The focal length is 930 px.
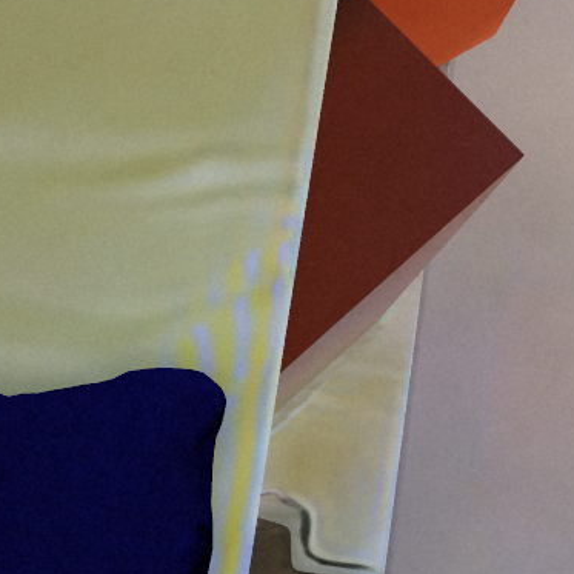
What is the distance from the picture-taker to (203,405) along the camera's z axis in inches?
7.93

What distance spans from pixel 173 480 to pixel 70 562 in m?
0.028

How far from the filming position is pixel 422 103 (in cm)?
33.1

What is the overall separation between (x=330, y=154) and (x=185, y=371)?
14.0cm

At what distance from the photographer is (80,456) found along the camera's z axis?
0.638ft

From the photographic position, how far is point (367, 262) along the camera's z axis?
1.030 feet

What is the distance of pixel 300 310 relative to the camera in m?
0.307

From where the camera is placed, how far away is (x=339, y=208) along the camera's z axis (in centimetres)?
31.8

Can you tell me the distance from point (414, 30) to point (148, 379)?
40.0 centimetres

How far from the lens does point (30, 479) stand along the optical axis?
0.630 feet

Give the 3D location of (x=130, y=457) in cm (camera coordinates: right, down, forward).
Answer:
(-3.4, 3.7, 19.6)

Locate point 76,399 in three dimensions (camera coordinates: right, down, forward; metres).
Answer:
(-0.045, 0.024, 0.198)

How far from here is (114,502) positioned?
7.59 inches

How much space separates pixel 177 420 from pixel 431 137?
0.167 m

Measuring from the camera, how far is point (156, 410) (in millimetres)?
199

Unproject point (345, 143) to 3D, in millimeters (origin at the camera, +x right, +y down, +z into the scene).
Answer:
(19, -47, 324)
